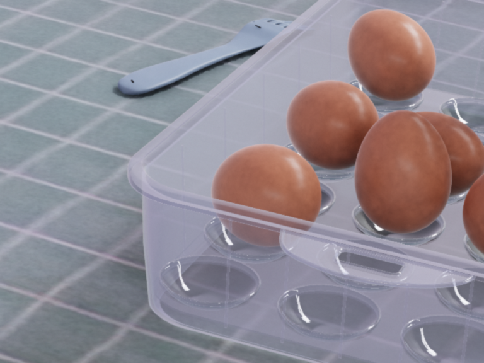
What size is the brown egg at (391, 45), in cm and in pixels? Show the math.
Physical span ≈ 4.7 cm
Opposite edges: (391, 10), (391, 101)
Span in the image = 101 - 10 = 91 px
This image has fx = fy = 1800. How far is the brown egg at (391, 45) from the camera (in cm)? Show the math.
Depth = focal length × physical span / span in the image = 1800 × 4.7 / 91 = 93.0 cm
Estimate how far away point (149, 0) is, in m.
1.084
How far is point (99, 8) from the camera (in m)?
1.064
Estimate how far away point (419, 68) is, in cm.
91.3
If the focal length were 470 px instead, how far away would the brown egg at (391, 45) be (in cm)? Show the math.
Depth = focal length × physical span / span in the image = 470 × 4.7 / 91 = 24.3 cm
